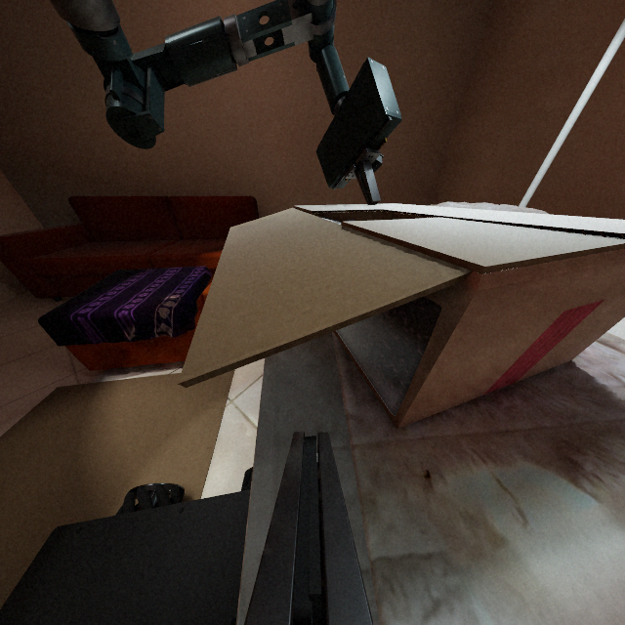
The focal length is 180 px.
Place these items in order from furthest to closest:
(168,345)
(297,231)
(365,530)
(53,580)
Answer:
(168,345), (53,580), (297,231), (365,530)

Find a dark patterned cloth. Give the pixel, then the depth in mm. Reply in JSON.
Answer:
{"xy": [165, 290], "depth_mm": 1068}

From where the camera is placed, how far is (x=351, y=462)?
12.9 cm

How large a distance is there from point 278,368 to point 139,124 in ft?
1.477

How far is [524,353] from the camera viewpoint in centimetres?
13.4

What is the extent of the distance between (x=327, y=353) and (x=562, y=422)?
0.657 feet

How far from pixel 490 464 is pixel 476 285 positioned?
0.136m

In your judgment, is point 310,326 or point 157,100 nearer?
point 310,326

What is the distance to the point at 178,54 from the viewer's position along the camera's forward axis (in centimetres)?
29.5

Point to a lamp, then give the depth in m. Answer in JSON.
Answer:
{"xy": [561, 141], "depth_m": 0.443}

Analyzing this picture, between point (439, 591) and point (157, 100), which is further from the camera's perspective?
point (157, 100)

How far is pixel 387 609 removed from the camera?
80mm

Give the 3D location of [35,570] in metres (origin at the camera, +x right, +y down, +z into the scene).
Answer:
(-0.569, 0.531, 0.372)

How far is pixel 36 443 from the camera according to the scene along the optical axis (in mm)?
777

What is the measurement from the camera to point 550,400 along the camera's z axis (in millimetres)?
160

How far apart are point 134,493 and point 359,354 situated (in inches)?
35.43

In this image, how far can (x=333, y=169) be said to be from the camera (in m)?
0.369

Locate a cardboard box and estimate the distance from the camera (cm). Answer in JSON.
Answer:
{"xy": [474, 352], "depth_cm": 10.4}

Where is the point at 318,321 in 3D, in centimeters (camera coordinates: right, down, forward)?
(0.2, 0.4, 6.8)

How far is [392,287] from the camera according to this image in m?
0.076
